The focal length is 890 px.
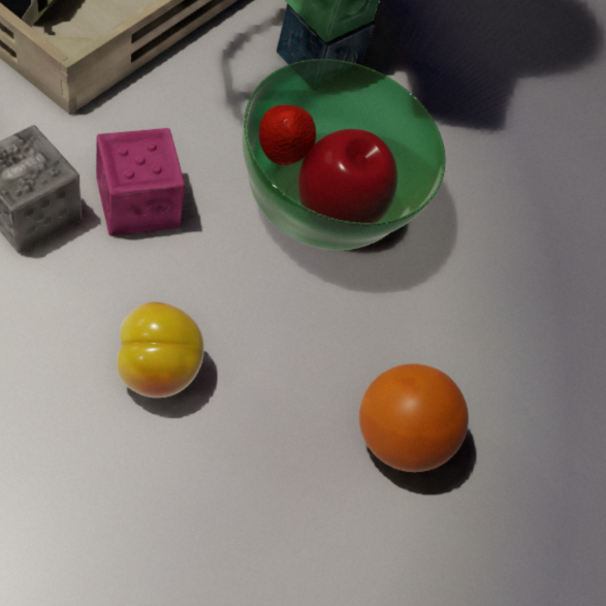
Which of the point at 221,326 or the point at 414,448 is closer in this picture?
the point at 414,448

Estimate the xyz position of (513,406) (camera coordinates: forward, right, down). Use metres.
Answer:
(0.661, 0.157, 0.077)

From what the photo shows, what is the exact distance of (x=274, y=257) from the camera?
0.687 meters

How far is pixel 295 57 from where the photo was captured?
77.6 centimetres

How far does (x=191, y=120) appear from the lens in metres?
0.739

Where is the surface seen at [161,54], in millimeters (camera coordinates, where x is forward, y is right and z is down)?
(769, -120, -212)

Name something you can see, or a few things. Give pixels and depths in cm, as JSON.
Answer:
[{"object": "grey patterned block", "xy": [39, 176], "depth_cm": 62.1}, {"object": "pink block", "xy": [138, 190], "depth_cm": 62.9}, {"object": "orange", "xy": [413, 396], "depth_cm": 56.9}, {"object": "yellow fruit", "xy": [170, 348], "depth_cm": 56.9}]

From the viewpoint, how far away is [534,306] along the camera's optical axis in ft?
2.331

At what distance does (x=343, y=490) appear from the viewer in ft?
1.976

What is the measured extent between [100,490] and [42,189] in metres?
0.209

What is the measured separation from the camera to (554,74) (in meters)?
0.850

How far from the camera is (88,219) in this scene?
673 millimetres

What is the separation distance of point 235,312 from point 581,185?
1.113 ft

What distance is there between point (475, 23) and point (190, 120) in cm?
31.0

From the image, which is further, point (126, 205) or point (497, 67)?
point (497, 67)

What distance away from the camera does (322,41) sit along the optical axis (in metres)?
0.738

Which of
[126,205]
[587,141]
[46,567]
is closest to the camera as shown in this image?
[46,567]

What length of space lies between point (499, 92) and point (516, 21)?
102mm
